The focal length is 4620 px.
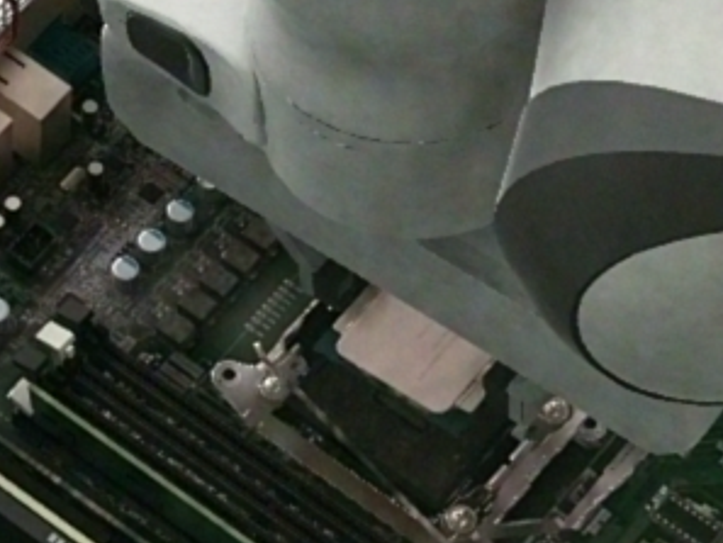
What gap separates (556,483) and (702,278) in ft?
1.03

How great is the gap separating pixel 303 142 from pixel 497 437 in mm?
197

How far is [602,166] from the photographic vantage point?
1.07 m

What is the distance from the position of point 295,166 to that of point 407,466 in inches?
6.94

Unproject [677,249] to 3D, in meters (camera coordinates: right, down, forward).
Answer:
(0.073, -0.005, 1.068)

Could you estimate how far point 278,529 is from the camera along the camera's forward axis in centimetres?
135.8

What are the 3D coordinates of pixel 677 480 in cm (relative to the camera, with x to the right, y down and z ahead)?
(9.5, 6.3, 138.0)

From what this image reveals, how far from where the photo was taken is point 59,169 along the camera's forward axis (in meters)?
1.42

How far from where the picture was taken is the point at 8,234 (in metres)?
1.41

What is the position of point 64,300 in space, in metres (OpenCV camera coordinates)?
(-0.090, 0.009, 1.395)

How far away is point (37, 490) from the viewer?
1293 millimetres

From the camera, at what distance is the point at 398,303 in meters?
1.35

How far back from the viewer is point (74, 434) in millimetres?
1349

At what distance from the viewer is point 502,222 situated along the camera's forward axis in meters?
1.10

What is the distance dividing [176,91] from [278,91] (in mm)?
102

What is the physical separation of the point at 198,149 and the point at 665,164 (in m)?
0.28

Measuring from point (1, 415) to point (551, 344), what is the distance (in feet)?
0.64

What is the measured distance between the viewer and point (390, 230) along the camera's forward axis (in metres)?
1.22
